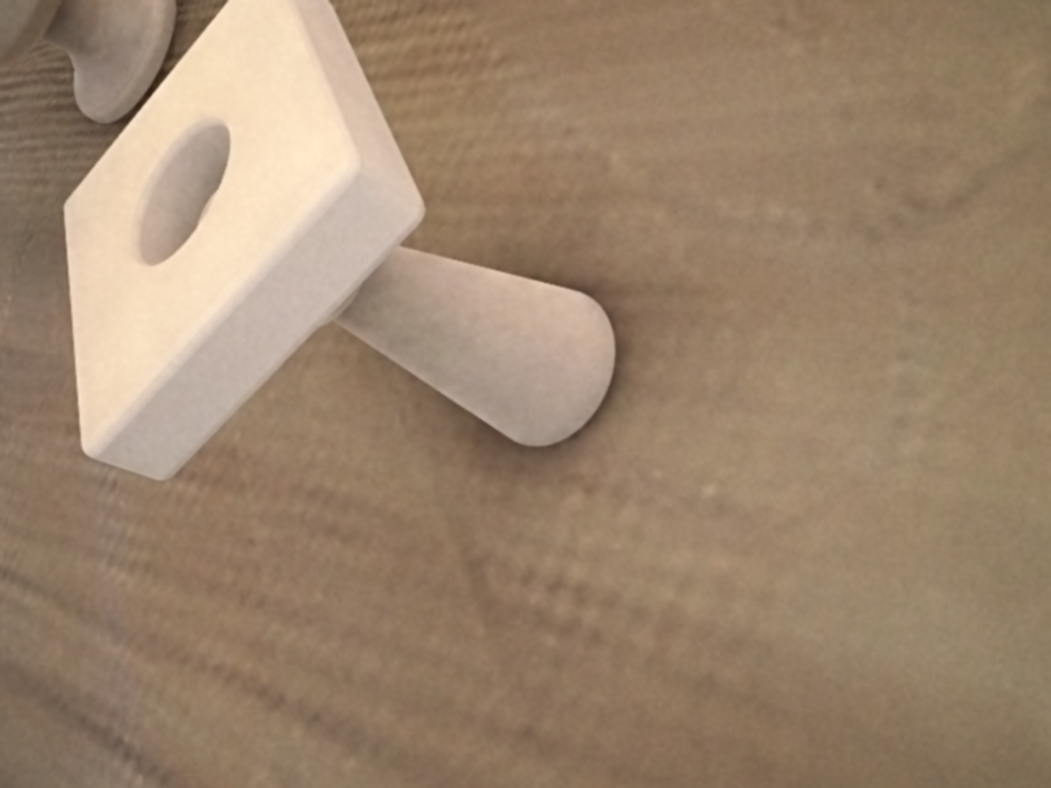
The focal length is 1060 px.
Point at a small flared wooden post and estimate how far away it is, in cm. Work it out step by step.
Pixel: (511, 383)
Opposite edges: (442, 393), (512, 275)
Size in the image = √((512 - 442)² + (393 - 275)²) = 137 px
Actual size ≈ 1.9 cm
Depth = focal length × actual size / size in the image = 1060 × 1.9 / 137 = 14.7 cm
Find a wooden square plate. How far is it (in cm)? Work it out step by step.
Pixel: (259, 85)
Opposite edges: (75, 368), (362, 72)
Size in the image = √((362 - 75)² + (368 - 72)²) = 412 px
Actual size ≈ 4.4 cm
Depth = focal length × actual size / size in the image = 1060 × 4.4 / 412 = 11.3 cm
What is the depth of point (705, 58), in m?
0.160
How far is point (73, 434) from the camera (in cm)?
25.5
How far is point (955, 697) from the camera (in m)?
0.114
